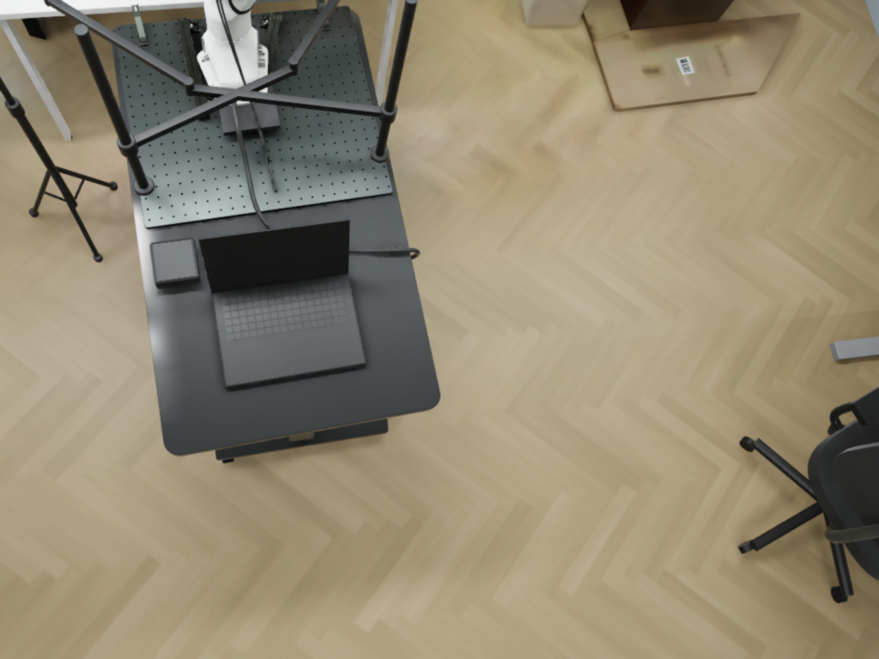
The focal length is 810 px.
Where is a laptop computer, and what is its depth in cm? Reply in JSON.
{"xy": [274, 284], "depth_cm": 206.6}
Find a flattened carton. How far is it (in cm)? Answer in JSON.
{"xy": [649, 62], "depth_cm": 338.6}
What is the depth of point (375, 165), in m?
2.217
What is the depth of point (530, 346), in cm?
294.7
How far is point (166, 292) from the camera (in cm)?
203.6
